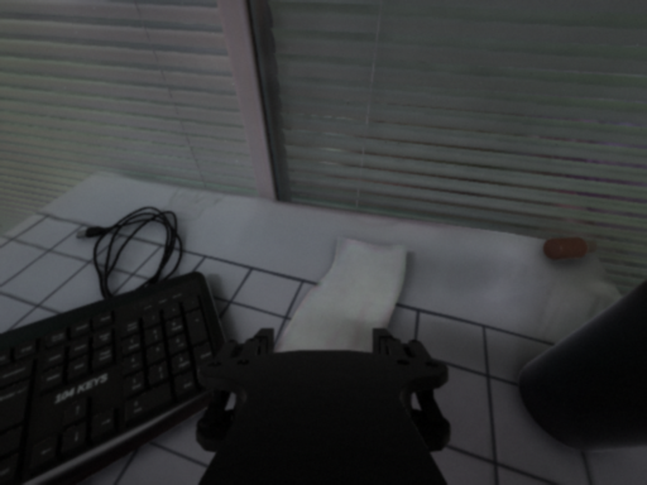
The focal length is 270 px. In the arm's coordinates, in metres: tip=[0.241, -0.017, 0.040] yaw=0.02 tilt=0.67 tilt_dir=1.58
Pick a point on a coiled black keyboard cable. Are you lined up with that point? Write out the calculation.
Coiled black keyboard cable: pixel (151, 281)
Spot straight below the gripper: (323, 392)
Error right in the picture ~ -0.203 m
Error up in the picture ~ 0.115 m
Picture right, in the arm's axes = (cos(yaw), sin(yaw)) = (cos(0.02), sin(0.02)) = (1.000, 0.020)
Picture up, in the arm's axes = (-sin(yaw), cos(yaw)) = (-0.020, 1.000)
Move = error right * picture right + error up * picture up = -0.203 * (1.000, 0.020) + 0.115 * (-0.020, 1.000) = (-0.205, 0.111) m
Target = tip + move = (0.241, -0.017) + (-0.205, 0.111) = (0.036, 0.094) m
Distance to move = sqrt((-0.205)**2 + 0.111**2) = 0.233 m
Lined up (within 0.02 m)? 0.233 >= 0.02, so no
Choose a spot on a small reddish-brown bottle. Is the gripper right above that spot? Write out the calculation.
Small reddish-brown bottle: pixel (557, 250)
Spot straight below the gripper: (323, 392)
Error right in the picture ~ 0.299 m
Error up in the picture ~ 0.157 m
Picture right, in the arm's axes = (cos(yaw), sin(yaw)) = (cos(0.02), sin(0.02)) = (1.000, 0.020)
Picture up, in the arm's axes = (-sin(yaw), cos(yaw)) = (-0.020, 1.000)
Move = error right * picture right + error up * picture up = 0.299 * (1.000, 0.020) + 0.157 * (-0.020, 1.000) = (0.296, 0.163) m
Target = tip + move = (0.241, -0.017) + (0.296, 0.163) = (0.537, 0.146) m
Distance to move = sqrt(0.296**2 + 0.163**2) = 0.338 m
Lined up (within 0.02 m)? 0.338 >= 0.02, so no
